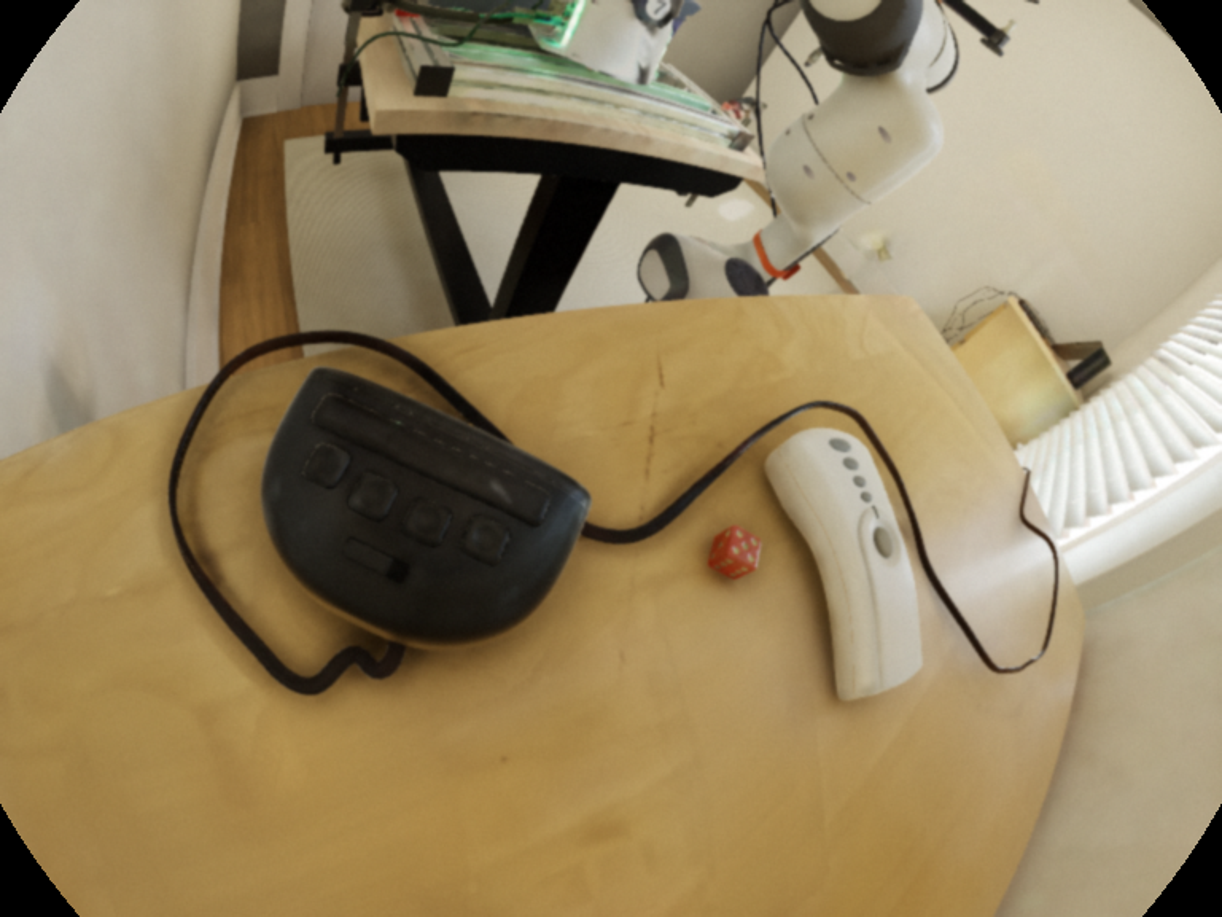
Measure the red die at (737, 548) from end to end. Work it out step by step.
True size ≈ 1.9 cm
Edge pixels: (724, 574), (746, 531)
Apparent size = √((746 - 724)² + (574 - 531)²) = 48 px
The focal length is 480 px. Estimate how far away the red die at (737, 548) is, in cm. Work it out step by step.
Depth = focal length × true size / apparent size = 480 × 1.9 / 48 = 19.0 cm
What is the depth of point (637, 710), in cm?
15.0
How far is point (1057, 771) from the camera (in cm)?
24.3
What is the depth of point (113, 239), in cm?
31.7
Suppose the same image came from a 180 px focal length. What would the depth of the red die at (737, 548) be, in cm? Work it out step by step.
Depth = focal length × true size / apparent size = 180 × 1.9 / 48 = 7.1 cm
